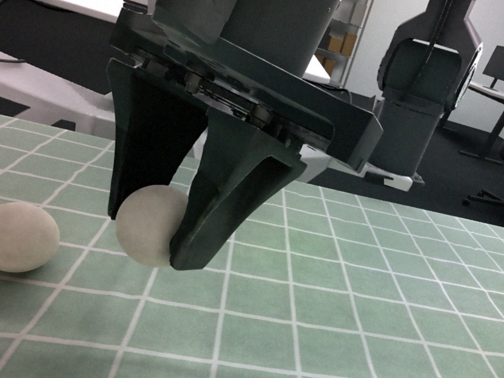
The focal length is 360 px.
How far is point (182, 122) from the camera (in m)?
0.178
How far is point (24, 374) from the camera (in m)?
0.163
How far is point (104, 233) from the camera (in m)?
0.261
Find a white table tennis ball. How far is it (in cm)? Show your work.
Pixel: (8, 235)
Edges: (17, 202), (17, 271)
Size in pixels = 271 - 202 = 69 px
Physical size ≈ 3.9 cm
Distance = focal length · physical size / size in pixels = 360 · 3.9 / 69 = 20.3 cm
